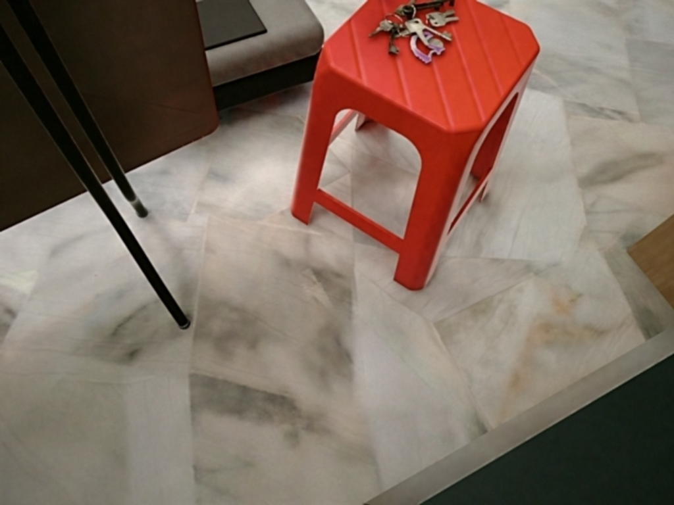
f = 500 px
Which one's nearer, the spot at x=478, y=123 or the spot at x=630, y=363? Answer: The spot at x=630, y=363.
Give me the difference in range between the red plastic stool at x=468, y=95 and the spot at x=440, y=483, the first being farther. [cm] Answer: Around 30.3 cm.
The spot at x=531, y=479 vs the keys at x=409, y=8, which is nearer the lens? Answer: The spot at x=531, y=479.
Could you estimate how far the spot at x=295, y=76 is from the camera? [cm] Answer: Around 119.6 cm.
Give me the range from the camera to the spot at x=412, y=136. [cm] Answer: Around 74.8 cm.
